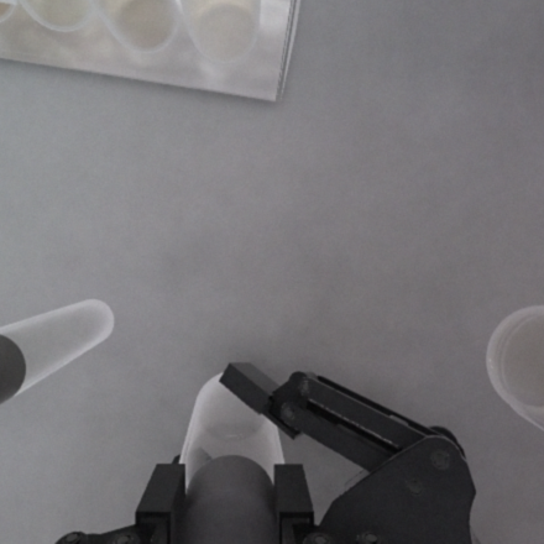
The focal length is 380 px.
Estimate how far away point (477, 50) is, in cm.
18.1
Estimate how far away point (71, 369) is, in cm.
17.9
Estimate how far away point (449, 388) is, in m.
0.18
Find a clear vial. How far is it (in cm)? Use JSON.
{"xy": [87, 318], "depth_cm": 15.2}
